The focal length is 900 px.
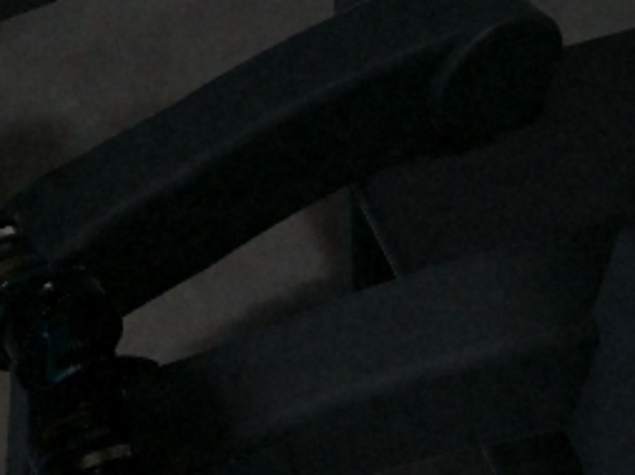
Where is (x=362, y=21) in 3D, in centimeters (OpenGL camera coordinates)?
(3.7, 18.1, -77.6)

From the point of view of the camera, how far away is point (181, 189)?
69.9 cm

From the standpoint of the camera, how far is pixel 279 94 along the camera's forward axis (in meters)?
0.733

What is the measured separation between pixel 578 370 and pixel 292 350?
185mm

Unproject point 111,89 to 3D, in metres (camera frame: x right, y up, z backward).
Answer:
(-0.374, 0.268, -1.636)

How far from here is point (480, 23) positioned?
75.6cm

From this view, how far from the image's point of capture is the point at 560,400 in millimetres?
616

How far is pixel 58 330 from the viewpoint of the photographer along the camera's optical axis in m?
0.648

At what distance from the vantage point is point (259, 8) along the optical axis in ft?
5.802

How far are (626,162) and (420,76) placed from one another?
0.695 feet

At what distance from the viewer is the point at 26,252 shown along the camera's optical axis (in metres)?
0.674

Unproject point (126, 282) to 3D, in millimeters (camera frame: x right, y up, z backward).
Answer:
(-156, -37, -729)

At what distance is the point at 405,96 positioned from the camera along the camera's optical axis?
777 mm

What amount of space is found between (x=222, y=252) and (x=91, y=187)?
0.136 metres

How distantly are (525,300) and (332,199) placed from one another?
864 millimetres

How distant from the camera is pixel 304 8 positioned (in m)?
1.761
